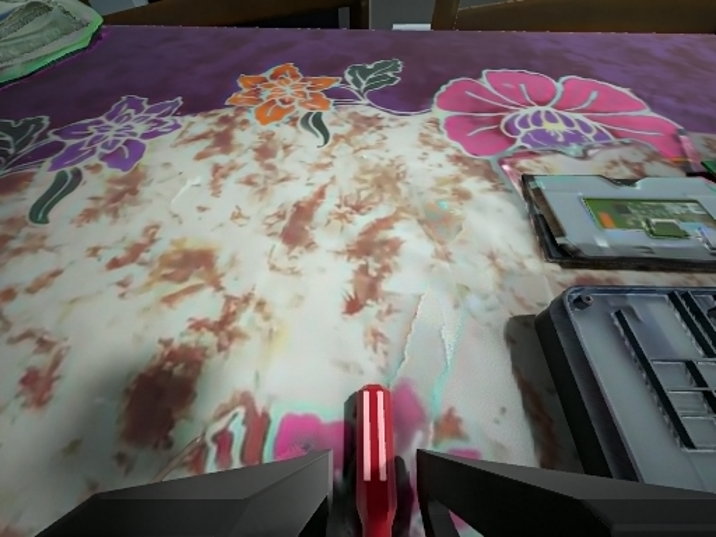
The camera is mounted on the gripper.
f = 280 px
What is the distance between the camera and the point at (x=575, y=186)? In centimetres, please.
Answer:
16.8 centimetres
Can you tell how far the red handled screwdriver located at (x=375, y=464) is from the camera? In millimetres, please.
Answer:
90 millimetres
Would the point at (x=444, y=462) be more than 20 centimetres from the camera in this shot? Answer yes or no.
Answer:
no
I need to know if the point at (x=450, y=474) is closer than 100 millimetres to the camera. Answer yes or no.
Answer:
yes
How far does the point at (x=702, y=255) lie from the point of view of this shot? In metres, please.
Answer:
0.137 metres
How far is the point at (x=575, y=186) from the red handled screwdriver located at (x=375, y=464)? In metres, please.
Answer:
0.186 metres
